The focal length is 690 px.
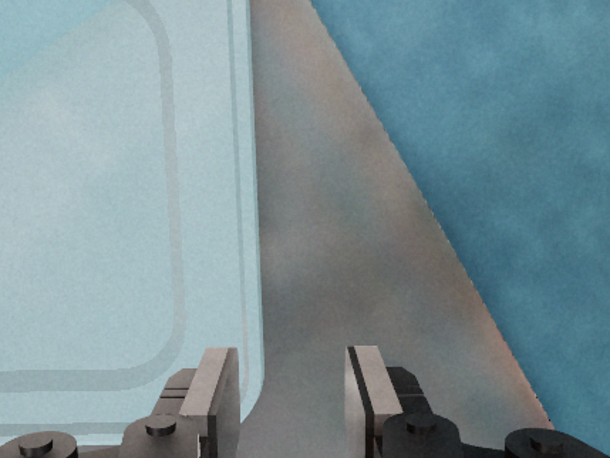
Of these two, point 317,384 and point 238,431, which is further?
point 317,384

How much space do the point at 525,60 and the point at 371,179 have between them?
0.165 feet

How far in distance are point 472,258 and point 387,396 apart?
7.9 centimetres

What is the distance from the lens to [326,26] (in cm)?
18.1

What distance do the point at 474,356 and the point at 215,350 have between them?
0.08m

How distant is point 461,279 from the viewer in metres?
0.19

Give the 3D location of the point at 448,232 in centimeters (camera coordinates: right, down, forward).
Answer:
(4.0, 0.1, 19.2)

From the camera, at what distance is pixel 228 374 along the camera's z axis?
0.14m

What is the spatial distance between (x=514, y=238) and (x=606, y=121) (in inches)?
1.53

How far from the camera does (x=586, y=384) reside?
202mm

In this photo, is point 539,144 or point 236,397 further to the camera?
point 539,144

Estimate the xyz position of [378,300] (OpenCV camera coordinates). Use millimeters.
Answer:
(21, 20, 192)

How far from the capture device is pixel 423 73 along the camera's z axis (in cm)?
18.4

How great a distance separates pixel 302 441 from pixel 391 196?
0.08m

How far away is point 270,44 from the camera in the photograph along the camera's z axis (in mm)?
178

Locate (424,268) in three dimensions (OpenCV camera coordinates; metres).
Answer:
(0.033, 0.011, 0.191)

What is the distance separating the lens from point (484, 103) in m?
0.19

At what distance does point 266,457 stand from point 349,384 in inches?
2.62

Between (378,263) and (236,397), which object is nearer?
(236,397)

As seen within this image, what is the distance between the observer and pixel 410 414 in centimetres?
11.1

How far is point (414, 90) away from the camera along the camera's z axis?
7.27 inches
